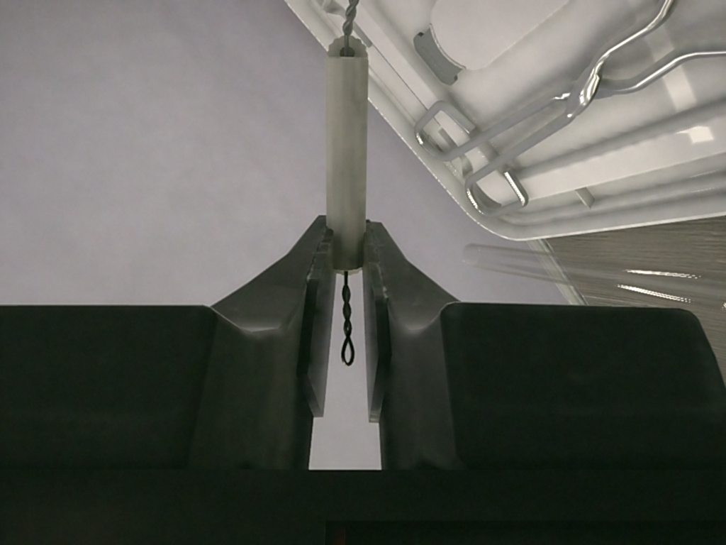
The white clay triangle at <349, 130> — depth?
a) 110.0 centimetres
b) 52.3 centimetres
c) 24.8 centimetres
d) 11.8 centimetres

d

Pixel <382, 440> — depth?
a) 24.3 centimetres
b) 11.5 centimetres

b

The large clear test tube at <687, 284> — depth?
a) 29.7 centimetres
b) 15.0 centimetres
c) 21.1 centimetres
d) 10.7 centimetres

c

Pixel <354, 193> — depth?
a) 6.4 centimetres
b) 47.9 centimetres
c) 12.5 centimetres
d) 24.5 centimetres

c

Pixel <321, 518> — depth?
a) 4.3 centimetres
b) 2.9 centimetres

b

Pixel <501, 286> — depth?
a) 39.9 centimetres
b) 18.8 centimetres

a

